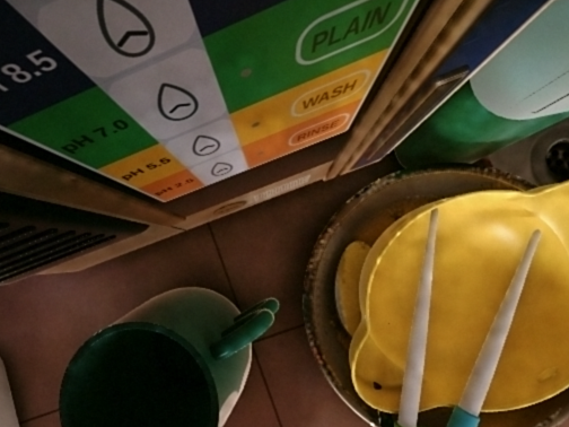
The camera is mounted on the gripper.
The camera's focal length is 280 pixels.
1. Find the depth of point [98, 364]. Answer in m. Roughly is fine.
0.12 metres
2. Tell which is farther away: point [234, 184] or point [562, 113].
point [562, 113]
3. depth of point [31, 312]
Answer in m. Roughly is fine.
0.18 metres
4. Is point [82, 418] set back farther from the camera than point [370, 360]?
no
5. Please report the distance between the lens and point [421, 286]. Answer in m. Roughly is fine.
0.15 metres
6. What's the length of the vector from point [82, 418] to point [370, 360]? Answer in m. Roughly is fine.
0.15 metres
